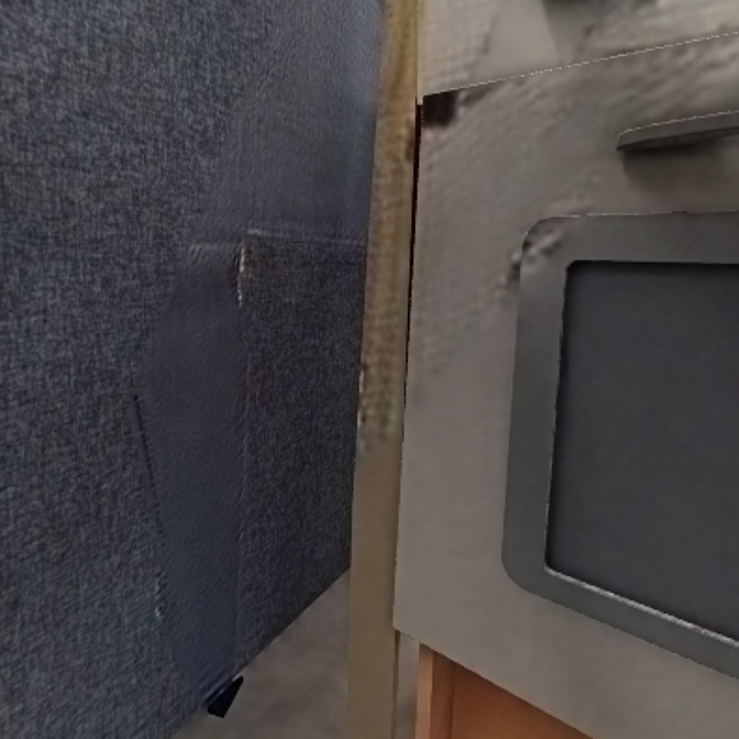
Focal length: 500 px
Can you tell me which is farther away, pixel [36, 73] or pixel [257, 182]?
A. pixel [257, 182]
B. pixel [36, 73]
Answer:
A
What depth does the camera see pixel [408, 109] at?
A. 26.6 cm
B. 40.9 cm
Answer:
A
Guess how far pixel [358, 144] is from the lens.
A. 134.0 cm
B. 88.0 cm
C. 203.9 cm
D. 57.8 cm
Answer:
D
